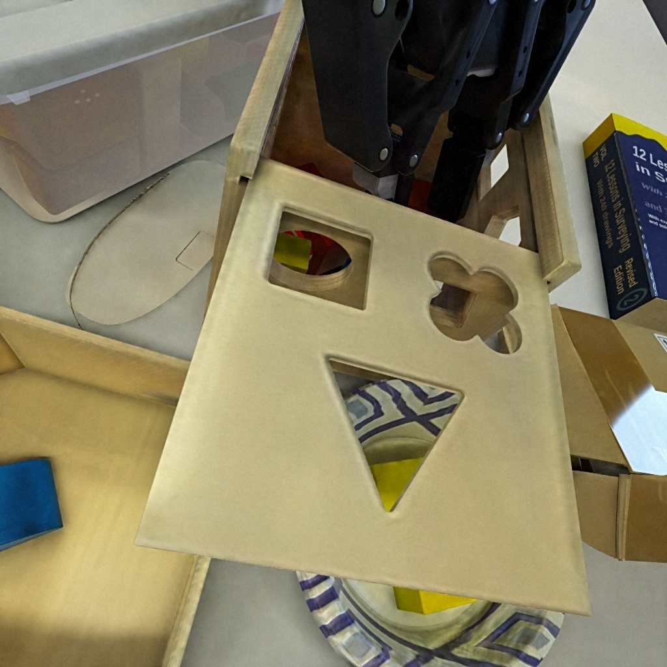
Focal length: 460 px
**Question:** Quick one: depth of the wooden shape sorter cube at 290,445 (centimeters)? Leave out the unit.
**Answer:** 12.3

**Question:** Find the distance between the oval card at 160,263 and the camera. Use centimeters. Leave out the unit.
**Answer:** 27.9

**Question:** Depth to pixel 213,312, please. Use centimeters. Leave out the unit.
**Answer:** 13.4

**Question:** How far does pixel 572,31 lie from the point of view of this shot (centimeters)? Leave out the unit.
**Answer:** 19.7

